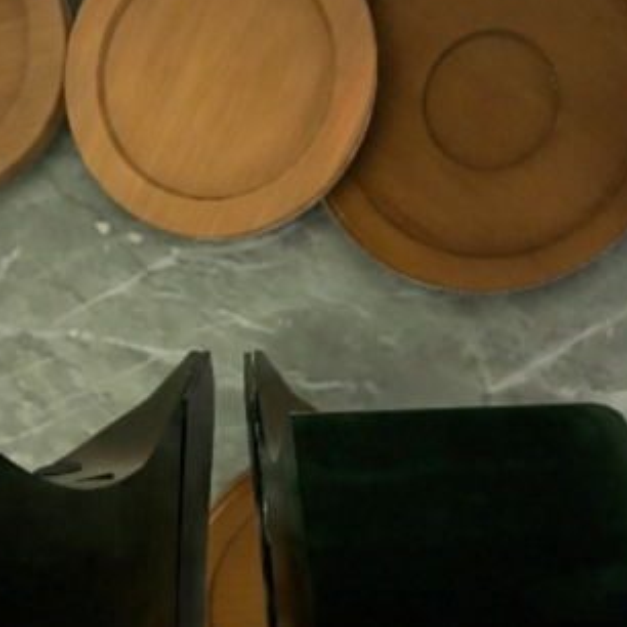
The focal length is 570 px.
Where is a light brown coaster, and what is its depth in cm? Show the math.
Location: (228, 68)
Edges: (65, 71), (376, 71)
Apparent span = 376 - 65 = 311 px
Actual span ~ 9.0 cm
Distance from the camera = focal length * actual span / apparent span = 570 * 9.0 / 311 = 16.5 cm
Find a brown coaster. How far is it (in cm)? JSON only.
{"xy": [527, 187], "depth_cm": 16.8}
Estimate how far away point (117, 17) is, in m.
0.166
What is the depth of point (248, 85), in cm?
16.1
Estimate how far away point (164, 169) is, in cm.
16.7
